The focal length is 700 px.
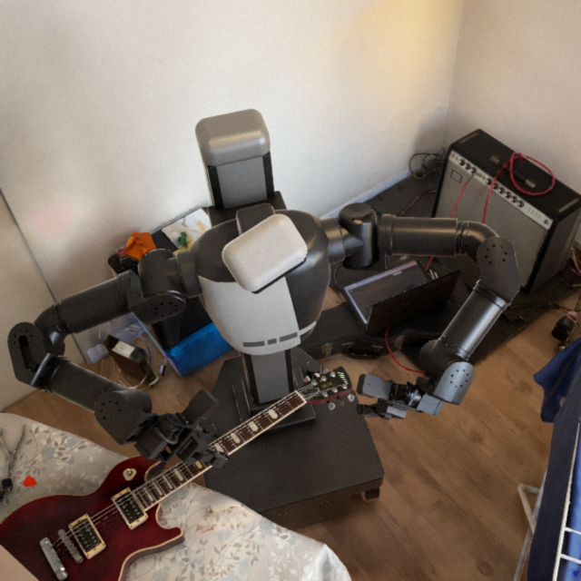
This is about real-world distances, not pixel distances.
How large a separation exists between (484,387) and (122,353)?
1436 mm

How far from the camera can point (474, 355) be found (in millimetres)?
2872

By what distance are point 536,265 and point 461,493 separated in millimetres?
998

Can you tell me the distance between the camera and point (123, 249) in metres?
2.594

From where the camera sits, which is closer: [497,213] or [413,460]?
[413,460]

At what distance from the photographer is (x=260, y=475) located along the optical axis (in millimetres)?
2313

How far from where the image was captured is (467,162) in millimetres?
3000

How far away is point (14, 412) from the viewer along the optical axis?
2846mm

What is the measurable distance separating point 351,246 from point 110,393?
0.603 metres

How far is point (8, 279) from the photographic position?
7.976 feet

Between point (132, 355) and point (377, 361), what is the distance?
3.230 feet

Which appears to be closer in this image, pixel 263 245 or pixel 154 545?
pixel 263 245

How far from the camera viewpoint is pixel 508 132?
3193 millimetres

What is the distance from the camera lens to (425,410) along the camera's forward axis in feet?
5.037

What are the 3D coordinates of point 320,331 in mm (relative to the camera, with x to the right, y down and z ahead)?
(123, 167, 2845)

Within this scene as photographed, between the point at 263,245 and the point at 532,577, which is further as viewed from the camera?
the point at 532,577

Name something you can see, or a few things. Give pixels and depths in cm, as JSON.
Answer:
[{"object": "black open laptop", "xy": [375, 311], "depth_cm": 264.6}]

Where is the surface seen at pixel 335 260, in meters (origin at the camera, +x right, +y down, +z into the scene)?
(0.100, -0.068, 1.567)
